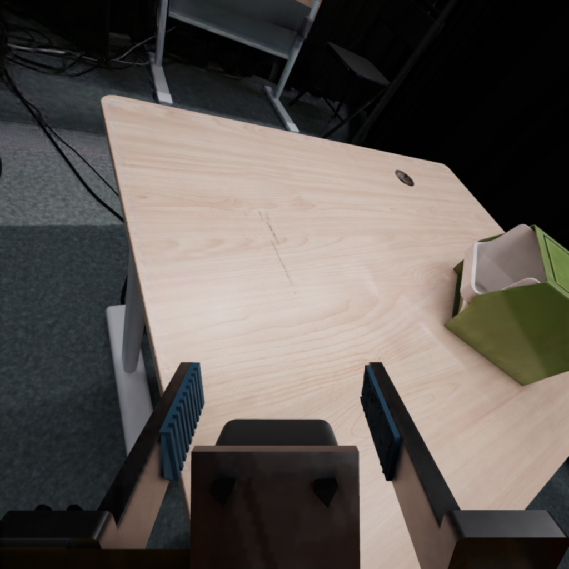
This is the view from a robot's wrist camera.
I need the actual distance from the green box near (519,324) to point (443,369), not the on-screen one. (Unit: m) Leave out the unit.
0.105
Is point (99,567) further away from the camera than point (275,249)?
no
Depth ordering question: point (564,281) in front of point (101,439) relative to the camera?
yes
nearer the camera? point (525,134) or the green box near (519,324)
green box near (519,324)
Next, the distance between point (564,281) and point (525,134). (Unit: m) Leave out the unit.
1.380
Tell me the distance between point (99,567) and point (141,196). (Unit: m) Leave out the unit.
0.321
